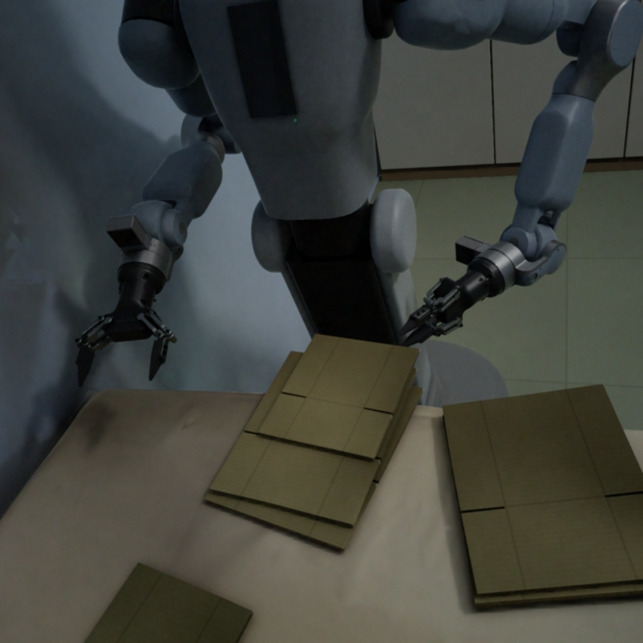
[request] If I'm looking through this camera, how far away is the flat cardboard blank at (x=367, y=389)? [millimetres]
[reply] 945
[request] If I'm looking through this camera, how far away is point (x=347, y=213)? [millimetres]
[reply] 1017
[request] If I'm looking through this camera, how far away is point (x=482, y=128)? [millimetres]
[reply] 2658
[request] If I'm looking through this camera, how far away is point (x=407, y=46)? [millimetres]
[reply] 2520
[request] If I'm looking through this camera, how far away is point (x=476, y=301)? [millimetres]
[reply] 1055
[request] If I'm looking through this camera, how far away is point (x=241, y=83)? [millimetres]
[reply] 891
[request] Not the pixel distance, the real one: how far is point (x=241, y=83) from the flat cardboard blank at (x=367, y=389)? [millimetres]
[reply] 462
